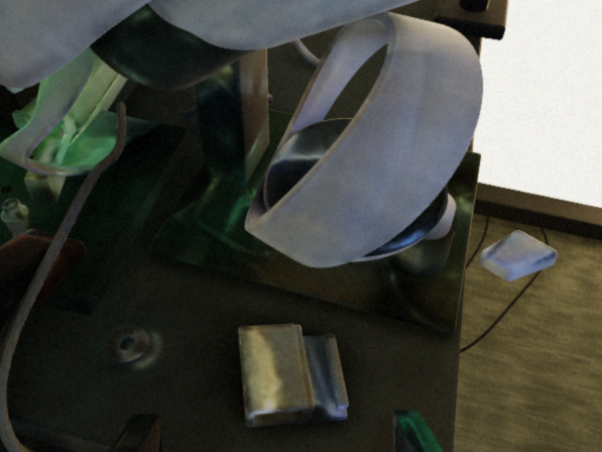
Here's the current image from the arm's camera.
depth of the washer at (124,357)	259 millimeters
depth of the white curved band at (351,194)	167 millimeters
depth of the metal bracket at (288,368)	245 millimeters
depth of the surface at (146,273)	295 millimeters
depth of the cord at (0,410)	232 millimeters
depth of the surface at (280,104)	400 millimeters
